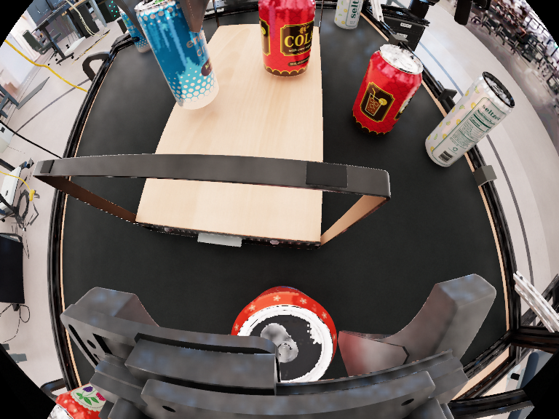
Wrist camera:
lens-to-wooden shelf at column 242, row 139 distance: 236 millimetres
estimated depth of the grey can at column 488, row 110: 151 millimetres
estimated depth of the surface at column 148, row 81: 338 millimetres
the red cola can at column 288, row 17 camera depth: 174 millimetres
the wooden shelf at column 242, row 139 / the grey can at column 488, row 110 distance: 286 millimetres
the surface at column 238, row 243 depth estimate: 210 millimetres
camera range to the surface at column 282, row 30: 191 millimetres
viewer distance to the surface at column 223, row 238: 212 millimetres
